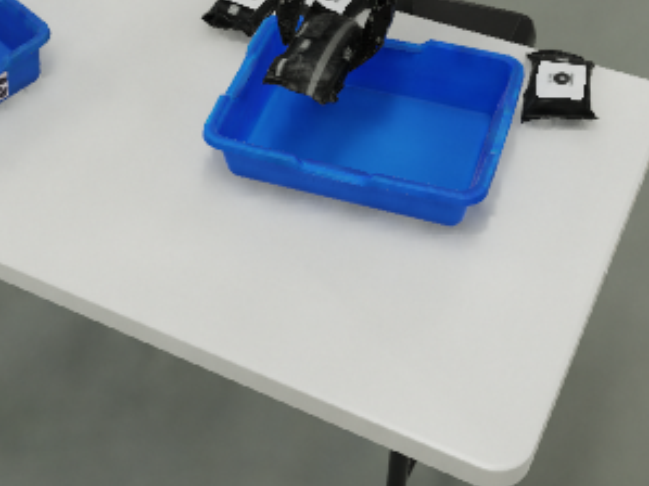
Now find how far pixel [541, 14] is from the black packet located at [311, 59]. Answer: Approx. 1.62 m.
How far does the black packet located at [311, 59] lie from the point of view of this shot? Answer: Approx. 1.14 m.
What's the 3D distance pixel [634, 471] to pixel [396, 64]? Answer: Approx. 0.92 m.
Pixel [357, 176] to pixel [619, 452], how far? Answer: Approx. 0.96 m.
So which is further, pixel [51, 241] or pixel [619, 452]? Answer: Pixel [619, 452].
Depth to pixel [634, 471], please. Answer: Approx. 1.86 m.
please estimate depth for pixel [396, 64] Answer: Approx. 1.30 m.
